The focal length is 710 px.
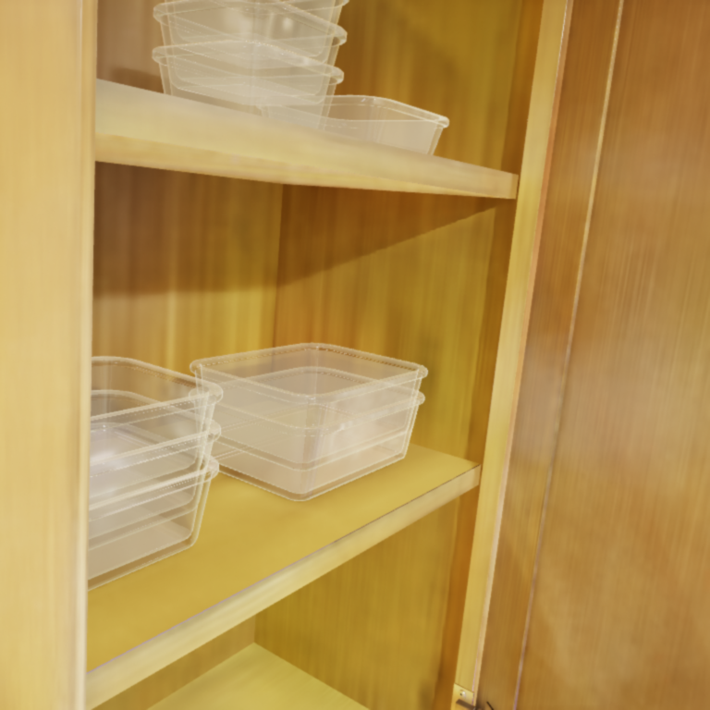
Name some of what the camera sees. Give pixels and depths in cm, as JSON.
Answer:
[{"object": "clear container", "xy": [309, 436], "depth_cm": 51.2}]

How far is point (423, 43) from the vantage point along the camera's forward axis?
0.637 m

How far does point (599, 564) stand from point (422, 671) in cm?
29.6

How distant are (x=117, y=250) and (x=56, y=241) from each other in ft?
1.343

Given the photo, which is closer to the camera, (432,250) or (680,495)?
(680,495)

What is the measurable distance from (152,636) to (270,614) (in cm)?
51.0

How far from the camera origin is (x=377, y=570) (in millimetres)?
735

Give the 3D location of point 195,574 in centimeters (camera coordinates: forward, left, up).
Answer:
(41.7, 9.4, -12.9)

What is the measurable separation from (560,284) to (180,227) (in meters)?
0.341

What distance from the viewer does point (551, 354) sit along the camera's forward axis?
21.84 inches

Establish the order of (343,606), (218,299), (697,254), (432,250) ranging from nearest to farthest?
(697,254), (432,250), (218,299), (343,606)

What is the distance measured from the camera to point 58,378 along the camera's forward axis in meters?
0.221

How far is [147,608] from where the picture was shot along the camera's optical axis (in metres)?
0.379

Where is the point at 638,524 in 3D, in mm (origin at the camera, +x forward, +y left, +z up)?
(463, -185, -111)

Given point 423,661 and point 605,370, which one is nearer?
point 605,370

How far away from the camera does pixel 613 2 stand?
49.4cm

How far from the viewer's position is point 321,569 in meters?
0.466

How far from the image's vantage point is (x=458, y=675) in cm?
66.3
